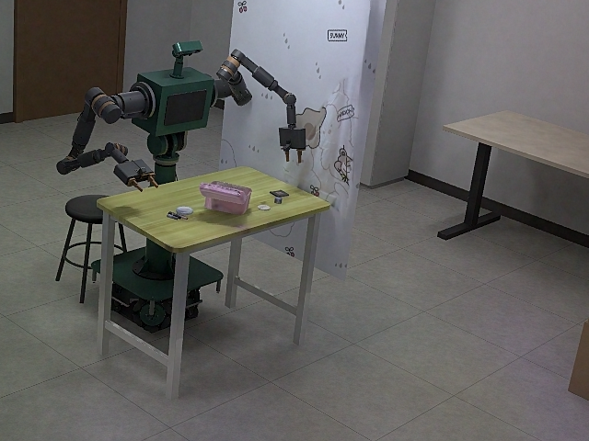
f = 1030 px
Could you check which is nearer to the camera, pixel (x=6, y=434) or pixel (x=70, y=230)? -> pixel (x=6, y=434)
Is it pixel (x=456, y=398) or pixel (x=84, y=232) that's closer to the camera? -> pixel (x=456, y=398)
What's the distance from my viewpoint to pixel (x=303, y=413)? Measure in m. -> 4.46 metres
